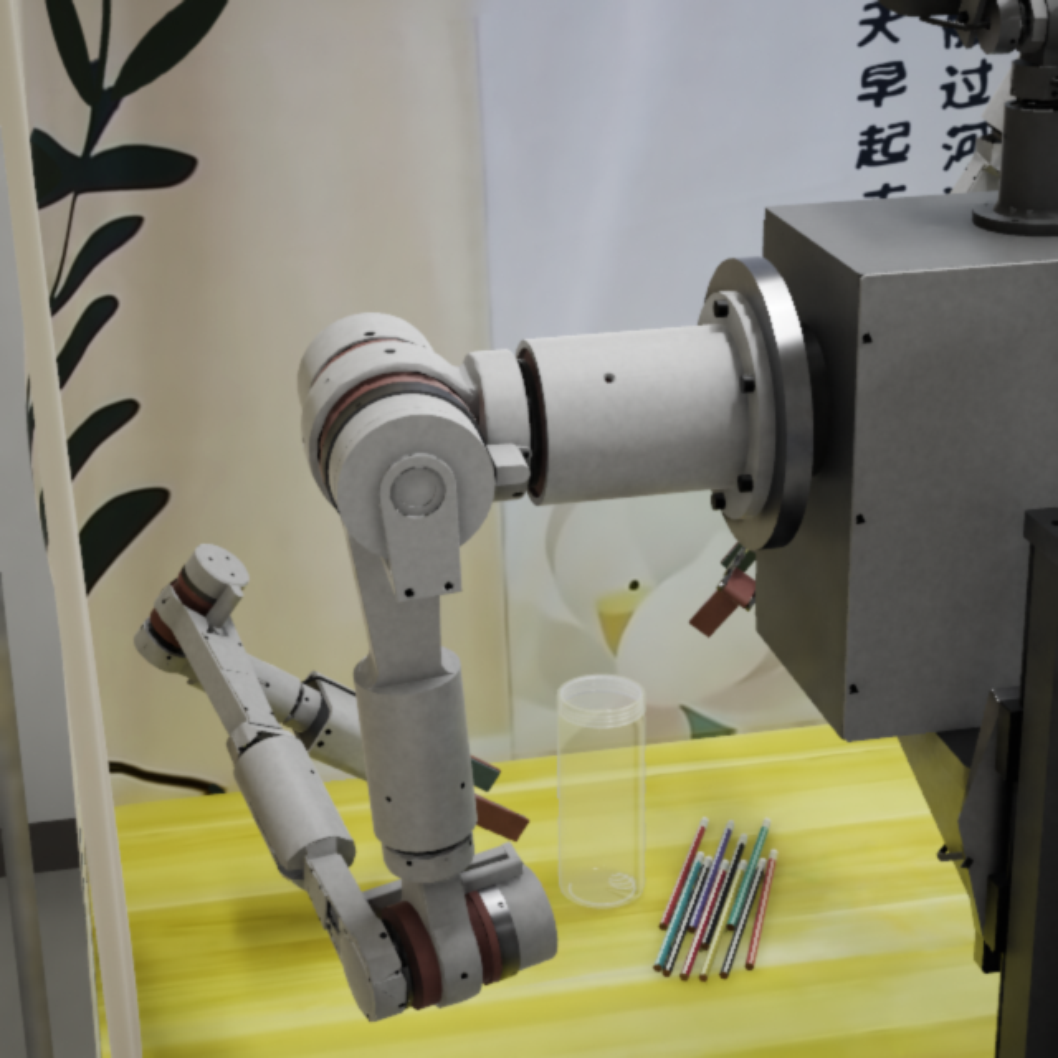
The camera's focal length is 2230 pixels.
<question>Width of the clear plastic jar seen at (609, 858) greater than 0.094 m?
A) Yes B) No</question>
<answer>B) No</answer>
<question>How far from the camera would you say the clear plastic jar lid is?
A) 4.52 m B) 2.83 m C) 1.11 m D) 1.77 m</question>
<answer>D) 1.77 m</answer>
